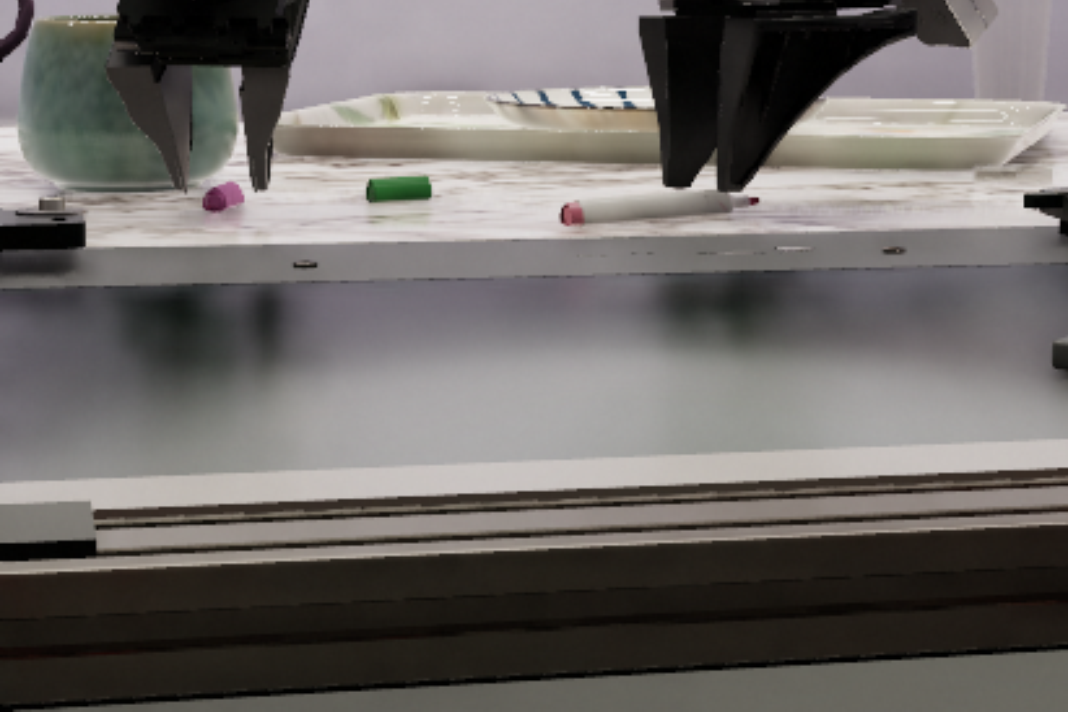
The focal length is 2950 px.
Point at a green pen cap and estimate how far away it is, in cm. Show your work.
Position in the image: (391, 185)
Edge pixels: (366, 191), (430, 187)
Span in pixels = √((430 − 366)² + (191 − 187)²) = 64 px
Real span ≈ 3.2 cm
Depth = focal length × real span ÷ span in pixels = 2950 × 3.2 ÷ 64 = 147.5 cm
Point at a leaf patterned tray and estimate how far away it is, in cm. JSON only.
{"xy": [458, 136], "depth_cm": 165.5}
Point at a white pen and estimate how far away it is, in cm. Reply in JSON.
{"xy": [572, 214], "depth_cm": 132.0}
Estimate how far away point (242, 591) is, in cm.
65.4
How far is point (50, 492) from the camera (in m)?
0.718
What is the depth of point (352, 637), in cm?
66.2
